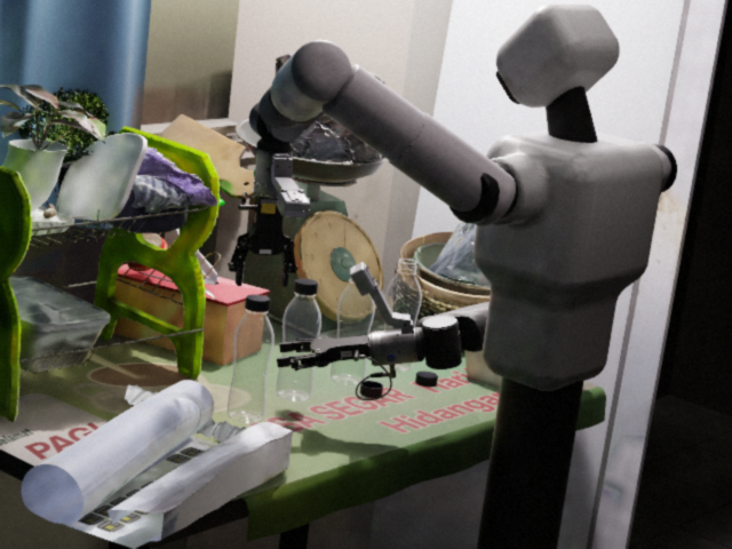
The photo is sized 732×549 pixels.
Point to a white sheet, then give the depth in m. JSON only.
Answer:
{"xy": [87, 482], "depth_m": 2.382}

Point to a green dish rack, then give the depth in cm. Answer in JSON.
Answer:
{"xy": [16, 217], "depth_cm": 266.8}

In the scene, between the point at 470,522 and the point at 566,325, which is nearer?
the point at 566,325

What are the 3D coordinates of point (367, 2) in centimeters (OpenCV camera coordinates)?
(0.4, -56.3, 360.1)

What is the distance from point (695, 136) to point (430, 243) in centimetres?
60.4

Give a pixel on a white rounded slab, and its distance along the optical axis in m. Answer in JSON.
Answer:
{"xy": [102, 168], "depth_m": 2.870}

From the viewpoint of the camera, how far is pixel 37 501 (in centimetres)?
242.7

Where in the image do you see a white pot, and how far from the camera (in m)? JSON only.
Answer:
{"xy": [37, 170], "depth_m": 2.762}

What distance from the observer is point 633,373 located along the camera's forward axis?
134.47 inches

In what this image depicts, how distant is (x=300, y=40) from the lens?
11.857ft

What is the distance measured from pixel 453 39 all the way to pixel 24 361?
1.263 meters

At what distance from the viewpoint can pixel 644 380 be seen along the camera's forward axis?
3.400 meters

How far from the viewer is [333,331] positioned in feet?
11.082

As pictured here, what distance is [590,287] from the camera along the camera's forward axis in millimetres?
2628

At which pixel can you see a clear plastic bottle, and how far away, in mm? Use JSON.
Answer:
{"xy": [246, 390], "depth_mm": 2846}

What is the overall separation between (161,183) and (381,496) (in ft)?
2.070

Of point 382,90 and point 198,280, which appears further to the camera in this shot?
point 198,280

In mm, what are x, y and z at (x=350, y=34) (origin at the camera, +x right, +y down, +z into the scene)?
(-32, -499, 3617)

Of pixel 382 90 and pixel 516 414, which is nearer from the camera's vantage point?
pixel 382 90

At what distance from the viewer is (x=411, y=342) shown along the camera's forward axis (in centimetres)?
282.5

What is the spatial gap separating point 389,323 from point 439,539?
1.097 m

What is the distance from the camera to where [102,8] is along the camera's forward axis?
3.097 m
